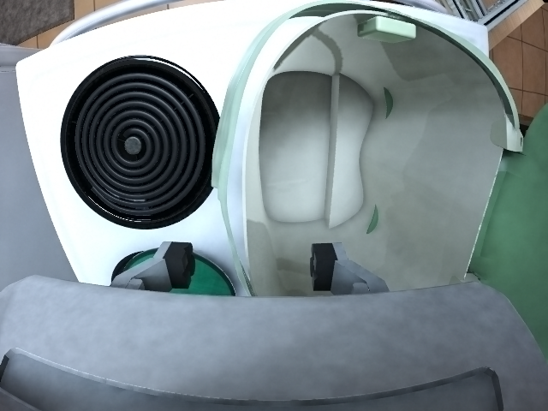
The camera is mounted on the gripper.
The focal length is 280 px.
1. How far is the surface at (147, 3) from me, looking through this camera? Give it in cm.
32 centimetres.
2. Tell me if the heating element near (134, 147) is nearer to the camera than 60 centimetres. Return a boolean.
True
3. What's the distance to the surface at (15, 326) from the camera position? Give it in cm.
6 centimetres.
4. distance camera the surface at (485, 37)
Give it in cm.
32 centimetres.
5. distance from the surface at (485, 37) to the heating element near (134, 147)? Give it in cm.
57 centimetres.
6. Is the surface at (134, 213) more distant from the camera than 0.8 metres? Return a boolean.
False
